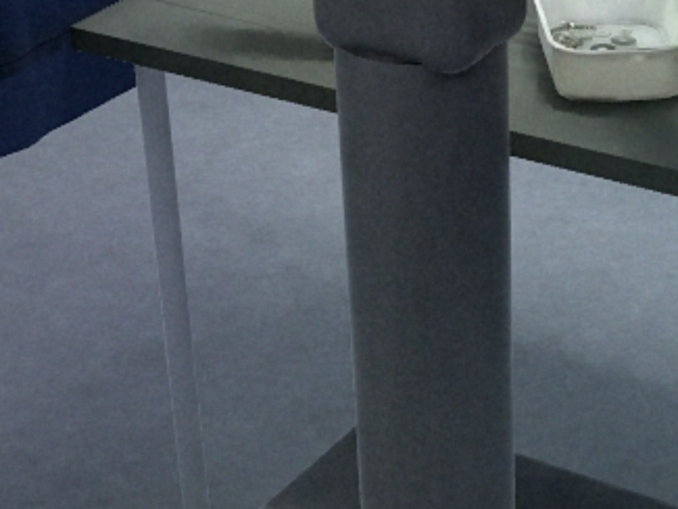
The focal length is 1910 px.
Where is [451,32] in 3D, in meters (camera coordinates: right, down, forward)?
(0.103, -0.203, 1.744)

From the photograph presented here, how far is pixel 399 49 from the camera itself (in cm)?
177.7

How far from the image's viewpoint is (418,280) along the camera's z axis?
1886mm

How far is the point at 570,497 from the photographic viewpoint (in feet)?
7.328

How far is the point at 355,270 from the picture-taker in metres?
1.931

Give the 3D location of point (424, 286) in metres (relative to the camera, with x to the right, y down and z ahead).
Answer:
(0.084, 0.032, 1.889)

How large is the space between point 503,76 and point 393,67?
0.120 m

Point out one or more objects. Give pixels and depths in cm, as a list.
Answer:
- white plastic tub (664, 30): 216.5 cm

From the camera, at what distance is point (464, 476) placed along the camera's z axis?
6.572 ft

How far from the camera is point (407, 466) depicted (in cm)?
199.9

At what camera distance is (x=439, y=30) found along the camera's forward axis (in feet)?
5.721

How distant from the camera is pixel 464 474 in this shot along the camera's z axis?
2.002m
